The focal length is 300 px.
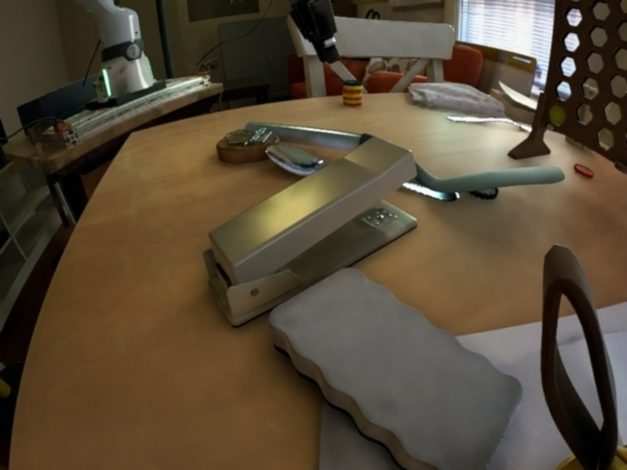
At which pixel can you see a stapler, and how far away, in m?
(334,210), 0.151 m

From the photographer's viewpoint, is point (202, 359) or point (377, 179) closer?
point (202, 359)

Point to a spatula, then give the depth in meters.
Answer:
[544, 176], 0.166 meters

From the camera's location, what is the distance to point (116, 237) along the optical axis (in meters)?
0.211

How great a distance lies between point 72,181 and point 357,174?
5.231ft

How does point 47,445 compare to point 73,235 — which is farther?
point 73,235

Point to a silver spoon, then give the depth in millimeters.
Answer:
(295, 162), 286 millimeters

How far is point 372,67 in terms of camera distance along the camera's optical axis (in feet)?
5.505

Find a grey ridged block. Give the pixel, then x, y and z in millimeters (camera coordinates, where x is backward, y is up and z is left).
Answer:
[340,334], at (-116, -39, -11)

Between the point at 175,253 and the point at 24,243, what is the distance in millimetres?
1827

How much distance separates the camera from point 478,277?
0.545 feet

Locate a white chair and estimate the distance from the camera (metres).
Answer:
(382, 37), 0.588 metres

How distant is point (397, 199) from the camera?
0.238 meters

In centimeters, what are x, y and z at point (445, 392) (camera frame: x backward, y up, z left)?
(-9.1, -5.6, -4.7)

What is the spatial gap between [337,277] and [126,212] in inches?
8.27

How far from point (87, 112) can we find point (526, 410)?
3.381ft

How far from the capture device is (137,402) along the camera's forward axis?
110 millimetres

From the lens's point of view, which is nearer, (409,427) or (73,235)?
(409,427)

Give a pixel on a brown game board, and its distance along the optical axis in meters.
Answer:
[584,26], 0.179 meters

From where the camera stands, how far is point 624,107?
0.576ft

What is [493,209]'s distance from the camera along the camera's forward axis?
225 millimetres

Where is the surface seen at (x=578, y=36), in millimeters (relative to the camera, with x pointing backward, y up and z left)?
(-192, 219, -292)

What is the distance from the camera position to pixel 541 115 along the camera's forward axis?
28.2 cm
